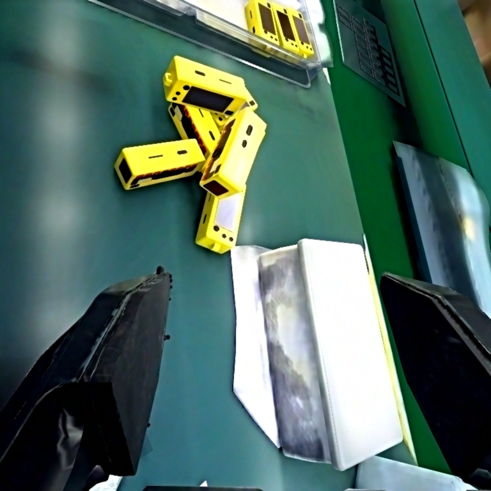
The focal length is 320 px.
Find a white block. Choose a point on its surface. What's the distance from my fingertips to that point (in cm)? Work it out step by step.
Where the fingertips would meet: at (272, 277), depth ≈ 10.5 cm
White block: at (330, 376), depth ≈ 20.9 cm
Ahead = object depth − fingertip depth = 20.9 − 10.5 = 10.4 cm
Right of the fingertips ≈ 4.6 cm
Down from the fingertips ≈ 7.4 cm
Distance = √(ahead² + right² + down²) = √(10.4² + 4.6² + 7.4²) = 13.6 cm
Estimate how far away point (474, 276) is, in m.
0.504
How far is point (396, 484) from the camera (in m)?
0.247
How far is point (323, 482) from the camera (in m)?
0.258
